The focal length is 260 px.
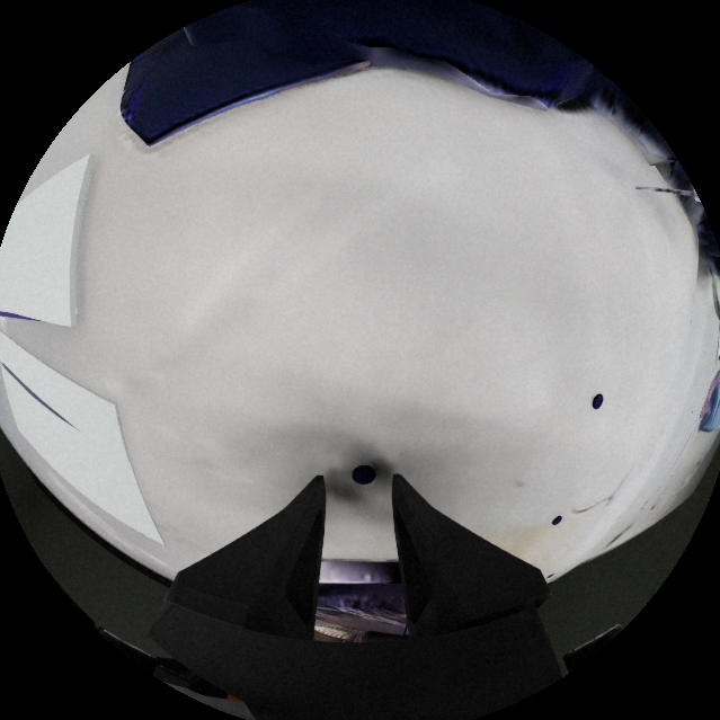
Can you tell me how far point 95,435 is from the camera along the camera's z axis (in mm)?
99

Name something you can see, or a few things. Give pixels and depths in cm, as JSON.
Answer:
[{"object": "white fabric sheet", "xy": [77, 438], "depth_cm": 10.2}, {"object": "navy garment", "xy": [243, 92], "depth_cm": 5.6}]

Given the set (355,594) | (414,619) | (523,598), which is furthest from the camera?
(355,594)

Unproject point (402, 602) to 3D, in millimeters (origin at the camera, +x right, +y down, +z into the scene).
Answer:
(25, 140, 102)

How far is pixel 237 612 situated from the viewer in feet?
0.08

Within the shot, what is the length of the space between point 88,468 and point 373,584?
8.94 inches

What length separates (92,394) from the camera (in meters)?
0.09

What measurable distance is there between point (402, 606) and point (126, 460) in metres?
0.18

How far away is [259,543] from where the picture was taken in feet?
0.16

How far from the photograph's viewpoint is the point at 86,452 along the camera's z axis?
10.5cm

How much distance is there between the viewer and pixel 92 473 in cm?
11.1

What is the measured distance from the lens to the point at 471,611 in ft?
0.09

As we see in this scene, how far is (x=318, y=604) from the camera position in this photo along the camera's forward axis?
10.1 centimetres

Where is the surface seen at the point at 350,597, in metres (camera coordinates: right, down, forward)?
(-0.005, 0.136, 0.104)

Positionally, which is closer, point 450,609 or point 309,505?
point 450,609

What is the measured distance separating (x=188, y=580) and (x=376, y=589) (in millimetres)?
130

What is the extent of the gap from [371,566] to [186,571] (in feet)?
0.43

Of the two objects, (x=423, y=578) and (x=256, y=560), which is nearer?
(x=256, y=560)
